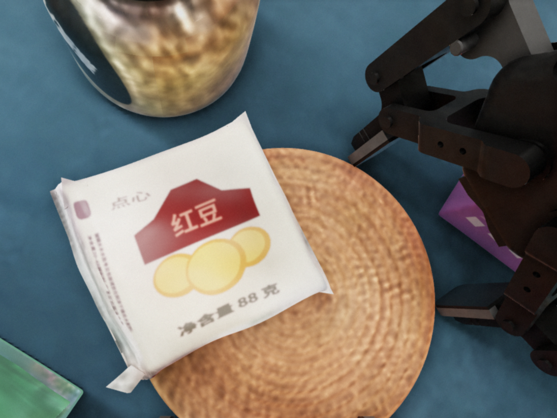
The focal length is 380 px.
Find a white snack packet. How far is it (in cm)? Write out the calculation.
Location: (146, 232)
Opposite edges: (88, 288), (284, 193)
Apparent span = √((284 - 88)² + (288 - 193)²) = 218 px
Actual span ≈ 9.1 cm
Depth = focal length × actual span / apparent span = 380 × 9.1 / 218 = 15.9 cm
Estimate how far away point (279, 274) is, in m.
0.156
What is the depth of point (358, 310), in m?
0.193
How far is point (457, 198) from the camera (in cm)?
20.4
